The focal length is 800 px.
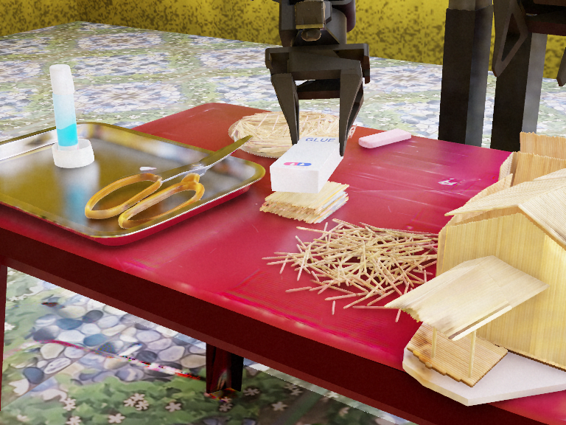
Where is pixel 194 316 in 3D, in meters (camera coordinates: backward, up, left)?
(-0.623, -0.082, 0.069)

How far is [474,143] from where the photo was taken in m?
1.387

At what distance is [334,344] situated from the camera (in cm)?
54.8

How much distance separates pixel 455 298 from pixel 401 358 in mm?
79

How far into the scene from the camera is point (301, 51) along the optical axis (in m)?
0.772

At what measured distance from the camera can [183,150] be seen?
34.51 inches

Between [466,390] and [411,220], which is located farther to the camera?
[411,220]

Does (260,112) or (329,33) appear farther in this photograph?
(260,112)

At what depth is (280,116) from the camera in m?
0.994

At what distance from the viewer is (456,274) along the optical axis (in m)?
0.491

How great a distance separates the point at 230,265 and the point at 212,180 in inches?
7.59

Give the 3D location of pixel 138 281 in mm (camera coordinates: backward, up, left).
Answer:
(-650, -56, 118)

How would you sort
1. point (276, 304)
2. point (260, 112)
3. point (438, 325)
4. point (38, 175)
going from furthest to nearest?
point (260, 112), point (38, 175), point (276, 304), point (438, 325)

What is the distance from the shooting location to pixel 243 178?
2.700ft

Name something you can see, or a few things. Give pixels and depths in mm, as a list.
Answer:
- pink rectangular block (392,134): 943 mm
- orange handled scissors (190,174): 794 mm
- white glue box (300,173): 700 mm
- white ring (62,161): 866 mm

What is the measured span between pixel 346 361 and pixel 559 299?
0.482 ft

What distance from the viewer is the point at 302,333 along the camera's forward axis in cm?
56.1

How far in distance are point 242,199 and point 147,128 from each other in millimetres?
275
